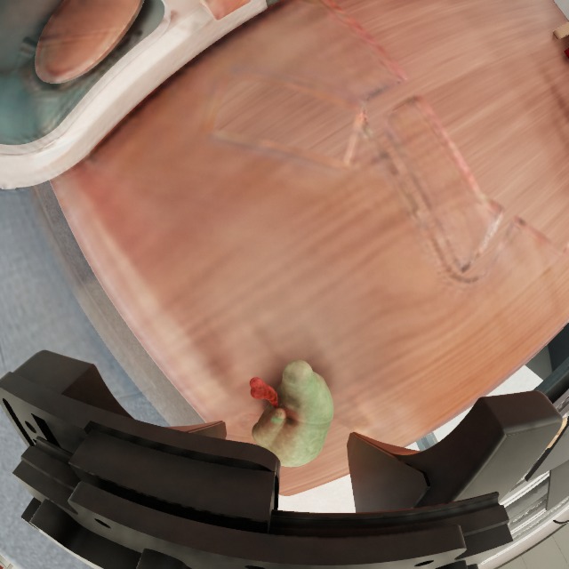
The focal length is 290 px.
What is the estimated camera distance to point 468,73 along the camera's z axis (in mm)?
109

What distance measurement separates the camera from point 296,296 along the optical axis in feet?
0.484

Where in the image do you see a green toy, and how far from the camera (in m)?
[289, 417], 0.130 m

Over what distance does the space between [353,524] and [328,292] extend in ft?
0.398

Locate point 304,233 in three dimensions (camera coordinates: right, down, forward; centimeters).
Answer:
(1.0, -2.5, 13.9)

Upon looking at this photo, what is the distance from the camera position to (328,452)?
0.571 feet

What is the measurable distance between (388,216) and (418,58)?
94mm

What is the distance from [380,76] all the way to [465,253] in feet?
0.345

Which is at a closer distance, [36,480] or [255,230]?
[36,480]

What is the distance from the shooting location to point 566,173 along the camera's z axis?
115 millimetres

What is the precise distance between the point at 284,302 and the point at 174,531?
5.08 inches

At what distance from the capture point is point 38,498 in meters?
0.027

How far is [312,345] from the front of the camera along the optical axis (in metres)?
0.154

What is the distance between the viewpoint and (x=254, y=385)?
0.125 metres

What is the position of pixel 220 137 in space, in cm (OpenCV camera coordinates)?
(-3.3, -7.4, 13.0)

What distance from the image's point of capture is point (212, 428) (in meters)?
0.120

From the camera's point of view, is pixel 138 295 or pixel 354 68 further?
pixel 138 295

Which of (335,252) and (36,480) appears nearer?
(36,480)
